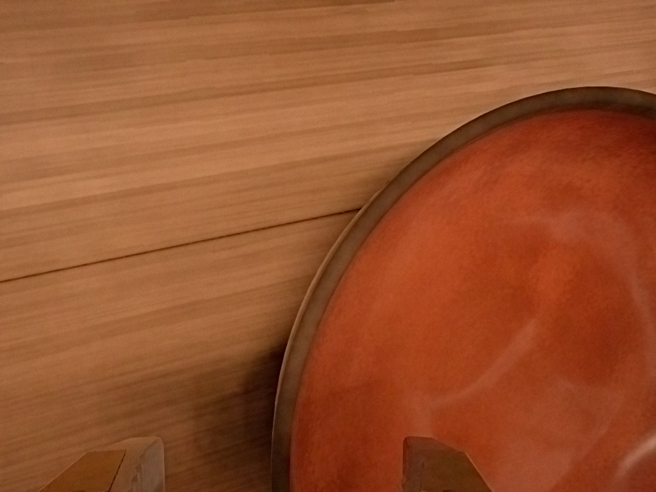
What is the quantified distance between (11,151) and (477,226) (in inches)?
5.94

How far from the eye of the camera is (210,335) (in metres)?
0.18

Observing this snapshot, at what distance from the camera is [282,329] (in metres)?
0.19

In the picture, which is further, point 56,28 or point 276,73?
point 276,73

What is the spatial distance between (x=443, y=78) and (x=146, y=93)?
4.07 inches

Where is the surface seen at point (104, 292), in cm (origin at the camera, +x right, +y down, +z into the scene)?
(-6.8, 1.4, 16.8)

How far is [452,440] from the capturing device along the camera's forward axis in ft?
0.68

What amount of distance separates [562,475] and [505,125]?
0.16 meters

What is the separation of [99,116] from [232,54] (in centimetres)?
4.5

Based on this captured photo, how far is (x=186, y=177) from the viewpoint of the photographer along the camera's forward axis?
173 millimetres

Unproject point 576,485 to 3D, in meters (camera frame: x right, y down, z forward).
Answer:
(0.103, 0.100, 0.230)

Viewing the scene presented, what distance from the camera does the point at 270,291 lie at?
0.19 metres

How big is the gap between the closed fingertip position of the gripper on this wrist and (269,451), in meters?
0.05

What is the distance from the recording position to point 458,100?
0.667 feet

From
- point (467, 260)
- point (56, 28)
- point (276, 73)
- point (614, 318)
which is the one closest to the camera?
point (56, 28)

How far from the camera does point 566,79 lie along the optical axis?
8.63 inches

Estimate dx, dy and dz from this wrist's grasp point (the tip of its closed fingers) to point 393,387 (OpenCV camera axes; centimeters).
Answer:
(3.5, -0.7, 5.4)

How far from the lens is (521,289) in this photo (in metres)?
0.21

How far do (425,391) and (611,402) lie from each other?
91 millimetres

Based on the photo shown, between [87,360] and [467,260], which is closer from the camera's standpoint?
[87,360]

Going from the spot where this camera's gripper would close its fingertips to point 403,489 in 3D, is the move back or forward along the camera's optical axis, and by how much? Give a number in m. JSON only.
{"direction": "back", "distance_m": 0.041}

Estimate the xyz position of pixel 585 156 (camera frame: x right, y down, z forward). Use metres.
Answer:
(0.091, -0.031, 0.194)

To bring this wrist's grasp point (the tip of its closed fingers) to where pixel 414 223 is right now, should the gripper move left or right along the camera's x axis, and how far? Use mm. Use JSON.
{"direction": "right", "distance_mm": 40}

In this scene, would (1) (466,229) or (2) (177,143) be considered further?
(1) (466,229)

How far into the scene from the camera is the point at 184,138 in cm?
17.1

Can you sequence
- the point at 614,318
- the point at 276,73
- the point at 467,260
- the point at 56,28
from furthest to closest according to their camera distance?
the point at 614,318
the point at 467,260
the point at 276,73
the point at 56,28

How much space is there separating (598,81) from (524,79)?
0.120ft
